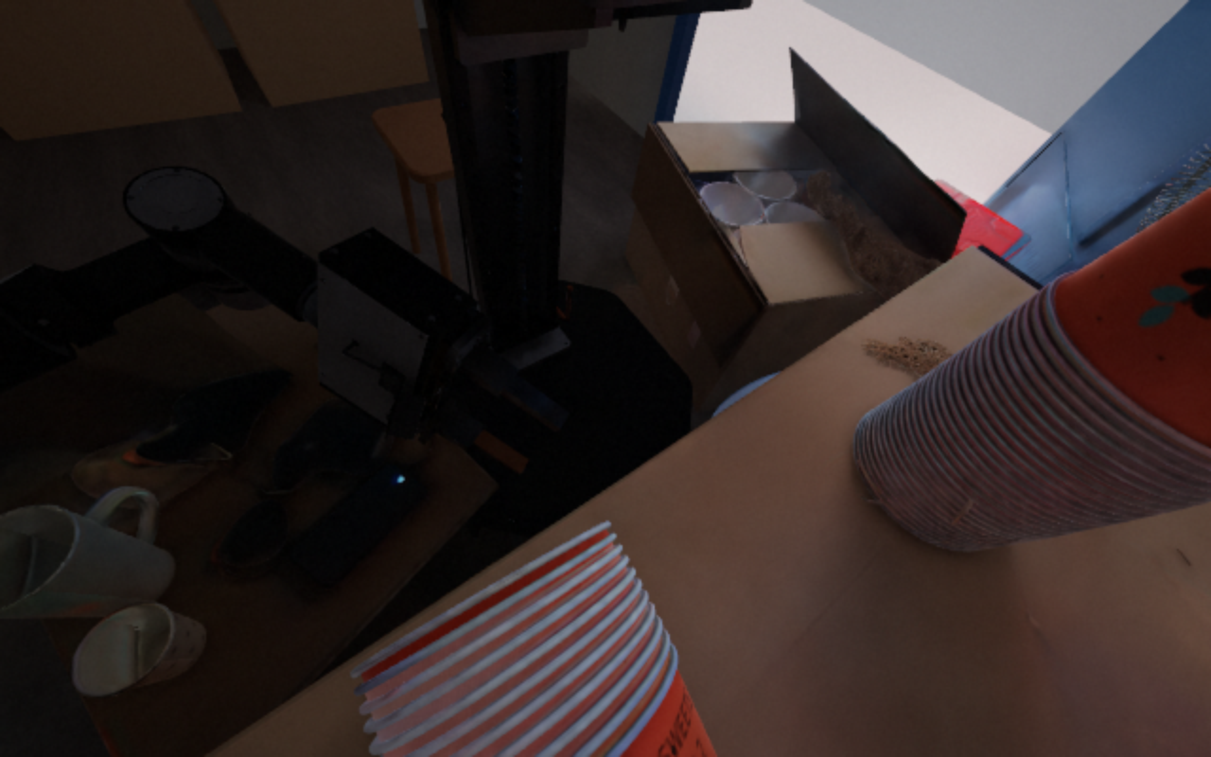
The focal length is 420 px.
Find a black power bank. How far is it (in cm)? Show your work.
Pixel: (373, 502)
Edge pixels: (355, 492), (397, 533)
Span in the image = sqrt((397 - 355)**2 + (533 - 492)**2) = 59 px
Physical span ~ 7.4 cm
Distance = focal length * physical span / span in the image = 420 * 7.4 / 59 = 52.7 cm
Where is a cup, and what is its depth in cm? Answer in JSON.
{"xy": [74, 570], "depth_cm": 36.7}
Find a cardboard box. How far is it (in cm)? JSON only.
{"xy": [907, 212], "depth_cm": 94.6}
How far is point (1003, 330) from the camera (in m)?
0.323
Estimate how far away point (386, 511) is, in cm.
52.4
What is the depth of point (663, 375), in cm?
89.2
